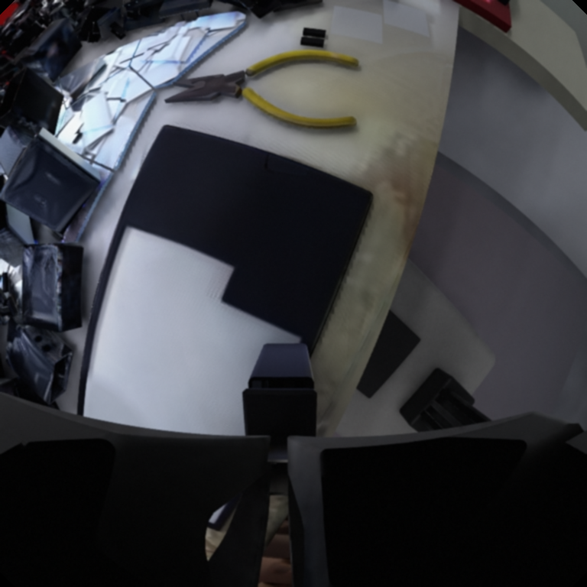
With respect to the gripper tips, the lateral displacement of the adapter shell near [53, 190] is 0.129 m left.
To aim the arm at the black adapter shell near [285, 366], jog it 0.001 m right and 0.026 m up.
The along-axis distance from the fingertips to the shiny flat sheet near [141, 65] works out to 0.027 m.
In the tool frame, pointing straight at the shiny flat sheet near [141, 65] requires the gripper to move up.
